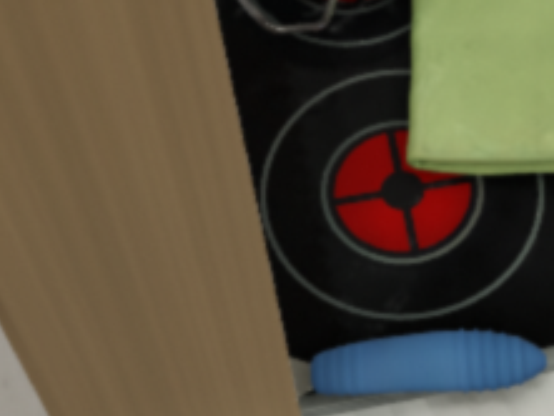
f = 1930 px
the point at column 329, row 98 further from lens than the point at column 229, row 204
1. No 2. Yes
Answer: 2
The fork at column 497, row 359 is less than 30 cm from camera, true?
1. No 2. Yes
Answer: 1
What is the distance between the camera and the point at column 231, row 58?
1. 77.1 cm 2. 53.7 cm
Answer: 1
From where the camera sits, does the point at column 419, row 126 lie nearer than the point at column 106, row 271?
1. Yes 2. No
Answer: 2
Now determine: the point at column 307, row 397 or the point at column 46, row 136, which is farther from the camera?
1. the point at column 307, row 397 2. the point at column 46, row 136
Answer: 1
